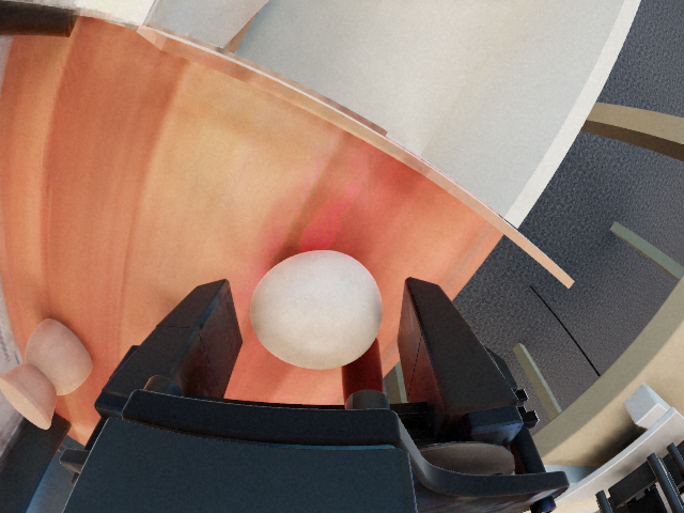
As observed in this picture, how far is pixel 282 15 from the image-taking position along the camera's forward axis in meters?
0.174

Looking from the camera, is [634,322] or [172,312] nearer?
[172,312]

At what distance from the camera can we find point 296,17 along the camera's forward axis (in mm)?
175

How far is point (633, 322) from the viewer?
84.8 centimetres

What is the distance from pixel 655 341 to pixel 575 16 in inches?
7.20

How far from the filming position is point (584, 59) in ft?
0.268

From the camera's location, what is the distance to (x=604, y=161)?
0.591 meters

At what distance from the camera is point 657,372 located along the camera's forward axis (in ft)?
0.400

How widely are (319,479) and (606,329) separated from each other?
4.257ft

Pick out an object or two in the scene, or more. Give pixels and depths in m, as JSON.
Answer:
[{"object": "beige container", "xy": [47, 370], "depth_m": 0.114}, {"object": "white ball", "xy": [342, 323], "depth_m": 0.084}]

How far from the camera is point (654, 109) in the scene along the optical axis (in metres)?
0.506

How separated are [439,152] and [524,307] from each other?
2.553ft

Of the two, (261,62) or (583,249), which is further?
(583,249)

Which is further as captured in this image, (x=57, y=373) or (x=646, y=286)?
(x=646, y=286)

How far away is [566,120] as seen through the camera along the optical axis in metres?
0.086

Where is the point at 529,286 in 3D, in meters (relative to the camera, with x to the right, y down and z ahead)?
(0.508, 0.082, 0.757)

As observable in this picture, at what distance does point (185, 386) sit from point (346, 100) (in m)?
0.203

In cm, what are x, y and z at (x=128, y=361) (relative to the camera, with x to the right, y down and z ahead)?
(-4.6, 2.3, 5.5)
